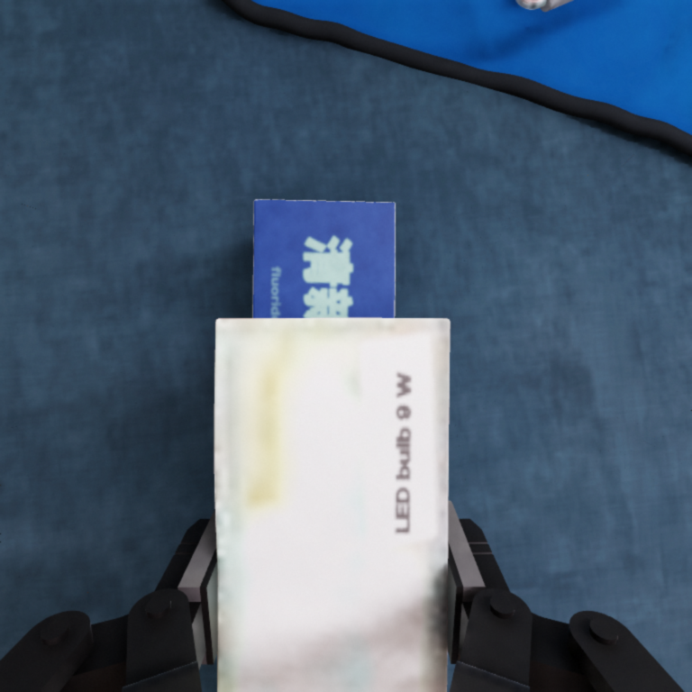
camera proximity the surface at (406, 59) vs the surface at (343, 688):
The surface at (343, 688)
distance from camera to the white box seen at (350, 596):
11.3 cm
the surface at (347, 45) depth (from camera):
22.2 cm
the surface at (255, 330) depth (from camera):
11.1 cm
